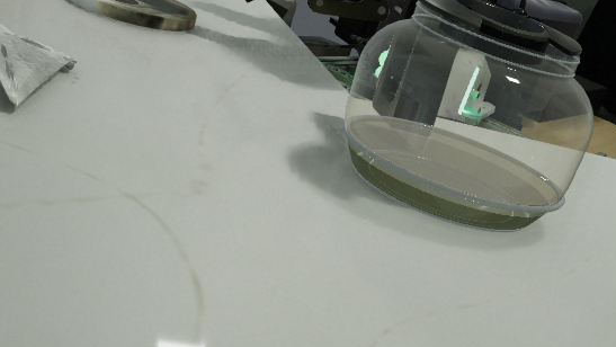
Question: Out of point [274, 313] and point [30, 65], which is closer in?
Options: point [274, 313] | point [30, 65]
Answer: point [274, 313]

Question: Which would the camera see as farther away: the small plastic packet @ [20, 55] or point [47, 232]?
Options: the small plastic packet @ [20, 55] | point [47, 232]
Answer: the small plastic packet @ [20, 55]

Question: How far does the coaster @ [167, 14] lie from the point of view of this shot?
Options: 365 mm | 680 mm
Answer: 680 mm

